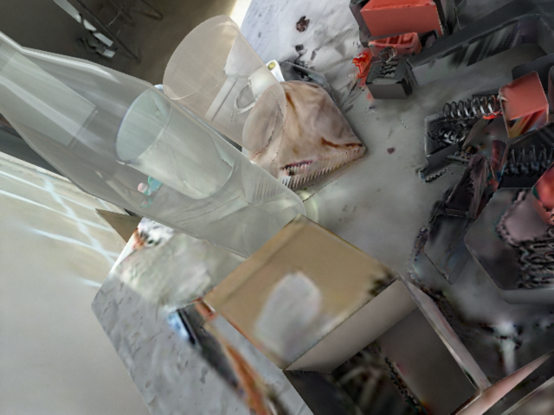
Query: What's the camera depth reading for the clear bottle at (171, 177)?
Result: 7.1 in
Query: Is the small open carton at (318, 303) in excess of 10 in from the lens?
Result: No
Query: Is the black clamp at (468, 40) less than 20 in from the camera?
Result: Yes
Query: For this image, determine the depth of the spot at pixel (487, 46).
Result: 8.9 in
Query: Find the difference in distance from the camera, the spot at pixel (460, 34) versus the spot at pixel (330, 348).
Result: 1.4 in
